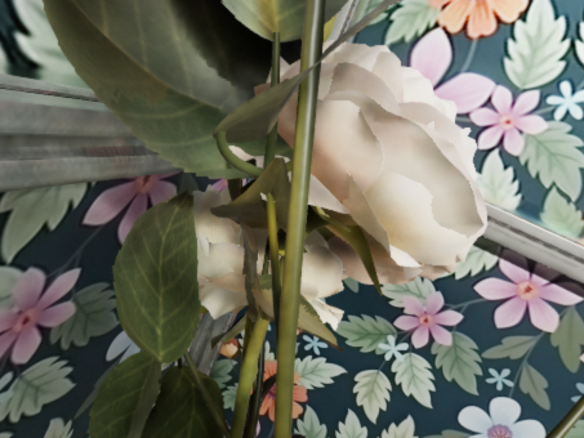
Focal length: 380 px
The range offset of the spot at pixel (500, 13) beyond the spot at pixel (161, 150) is 10.1 inches.
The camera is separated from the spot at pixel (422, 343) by 16.8 inches.
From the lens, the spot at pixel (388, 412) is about 17.9 inches away.
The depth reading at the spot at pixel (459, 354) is 16.4 inches.
